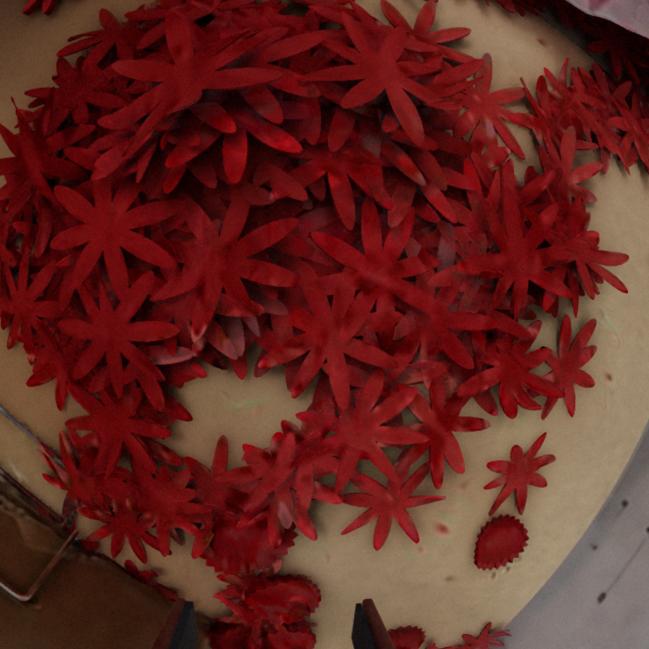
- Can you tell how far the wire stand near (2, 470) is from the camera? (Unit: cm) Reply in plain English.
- From where the picture was taken, the wire stand near (2, 470) is about 15.6 centimeters away.
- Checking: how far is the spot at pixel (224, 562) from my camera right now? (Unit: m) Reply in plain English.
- From where the picture was taken, the spot at pixel (224, 562) is about 0.172 meters away.
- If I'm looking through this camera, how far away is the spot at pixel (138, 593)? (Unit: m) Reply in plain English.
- The spot at pixel (138, 593) lies at roughly 0.165 meters from the camera.
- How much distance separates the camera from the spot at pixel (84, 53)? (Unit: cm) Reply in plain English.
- In camera coordinates, the spot at pixel (84, 53) has a depth of 13.5 centimeters.
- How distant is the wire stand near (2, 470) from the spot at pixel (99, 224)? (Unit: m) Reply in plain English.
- As the crow flies, the spot at pixel (99, 224) to the wire stand near (2, 470) is 0.184 meters.
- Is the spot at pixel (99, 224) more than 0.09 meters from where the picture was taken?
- Yes.
